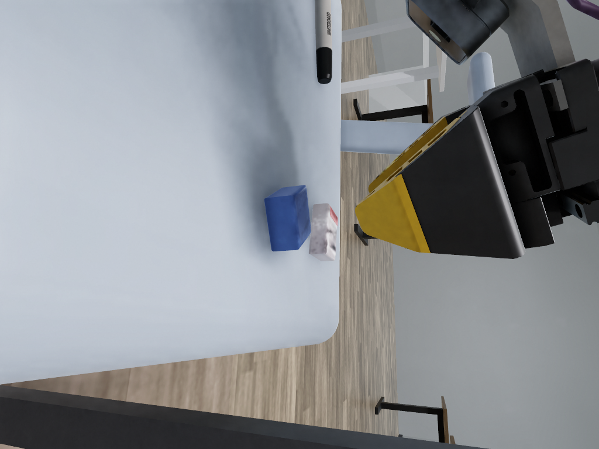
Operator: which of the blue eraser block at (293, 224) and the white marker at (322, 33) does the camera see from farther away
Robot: the white marker
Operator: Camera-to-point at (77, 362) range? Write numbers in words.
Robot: one hundred five millimetres
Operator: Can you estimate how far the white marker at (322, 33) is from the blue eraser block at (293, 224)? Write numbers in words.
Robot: two hundred twenty-seven millimetres
